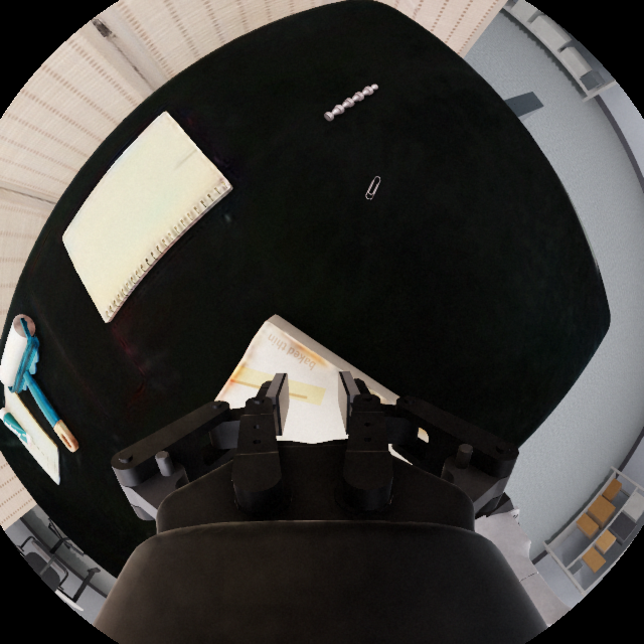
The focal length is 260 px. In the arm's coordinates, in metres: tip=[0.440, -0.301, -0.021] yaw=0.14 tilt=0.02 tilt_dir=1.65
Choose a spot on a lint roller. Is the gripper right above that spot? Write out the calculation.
Lint roller: pixel (25, 338)
Where the gripper would land: (313, 365)
Offset right in the image ≈ -0.429 m
Offset up in the image ≈ 0.018 m
Image right, in the arm's axes = (cos(yaw), sin(yaw)) = (cos(0.14), sin(0.14)) = (0.990, 0.140)
Image up, in the arm's axes = (-sin(yaw), cos(yaw)) = (-0.140, 0.990)
Move = offset right × image right + offset up × image up = -0.429 × (0.990, 0.140) + 0.018 × (-0.140, 0.990) = (-0.427, -0.042) m
Goal = tip + move = (0.440, -0.301) + (-0.427, -0.042) = (0.013, -0.343) m
Distance to move = √((-0.427)² + (-0.042)²) = 0.429 m
Lined up (within 0.02 m)? 0.429 ≥ 0.02, so no
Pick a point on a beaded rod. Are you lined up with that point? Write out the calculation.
Beaded rod: pixel (360, 96)
Where the gripper would land: (313, 365)
Offset right in the image ≈ 0.055 m
Offset up in the image ≈ 0.270 m
Image right, in the arm's axes = (cos(yaw), sin(yaw)) = (cos(0.14), sin(0.14)) = (0.990, 0.140)
Image up, in the arm's axes = (-sin(yaw), cos(yaw)) = (-0.140, 0.990)
Move = offset right × image right + offset up × image up = 0.055 × (0.990, 0.140) + 0.270 × (-0.140, 0.990) = (0.017, 0.275) m
Goal = tip + move = (0.440, -0.301) + (0.017, 0.275) = (0.457, -0.026) m
Distance to move = √(0.017² + 0.275²) = 0.276 m
Lined up (within 0.02 m)? 0.276 ≥ 0.02, so no
